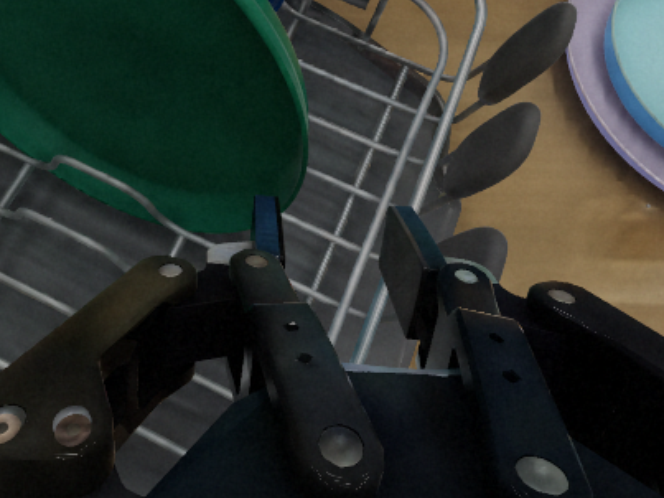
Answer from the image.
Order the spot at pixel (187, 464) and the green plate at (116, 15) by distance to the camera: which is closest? the spot at pixel (187, 464)
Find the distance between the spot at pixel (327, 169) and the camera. 33.9 cm
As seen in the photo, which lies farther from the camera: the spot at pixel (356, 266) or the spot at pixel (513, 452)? the spot at pixel (356, 266)
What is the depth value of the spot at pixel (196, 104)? 22.6 cm
